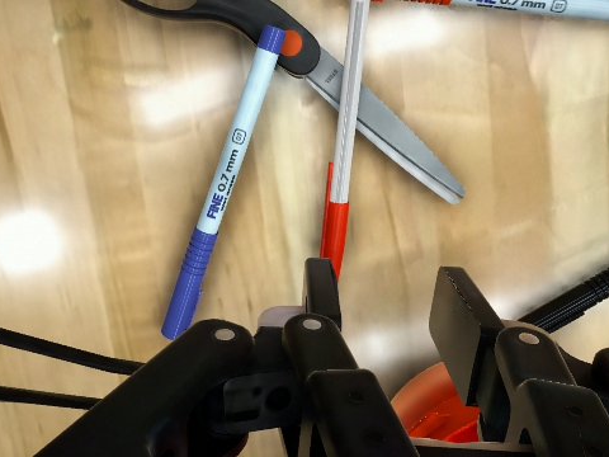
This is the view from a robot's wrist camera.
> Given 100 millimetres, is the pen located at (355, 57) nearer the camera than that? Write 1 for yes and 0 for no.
0
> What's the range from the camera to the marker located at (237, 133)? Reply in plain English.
Close to 227 millimetres.
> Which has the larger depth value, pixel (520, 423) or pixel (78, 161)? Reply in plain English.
Pixel (78, 161) is the more distant one.
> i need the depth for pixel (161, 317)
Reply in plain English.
The camera is 261 millimetres from pixel (161, 317).
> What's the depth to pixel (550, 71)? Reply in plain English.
About 248 millimetres from the camera.
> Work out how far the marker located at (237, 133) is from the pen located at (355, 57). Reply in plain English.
Just about 56 millimetres.
